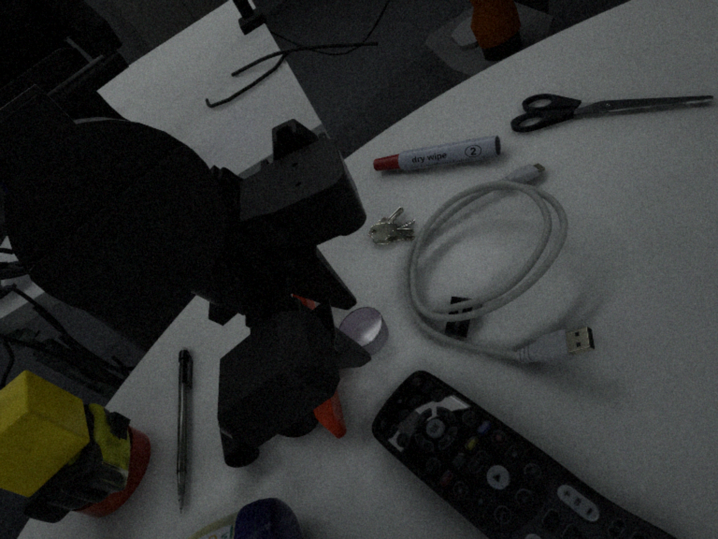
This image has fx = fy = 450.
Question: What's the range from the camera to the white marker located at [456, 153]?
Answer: 0.402 m

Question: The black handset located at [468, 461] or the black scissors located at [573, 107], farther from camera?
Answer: The black scissors

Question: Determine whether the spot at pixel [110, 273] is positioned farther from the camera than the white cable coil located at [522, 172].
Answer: No

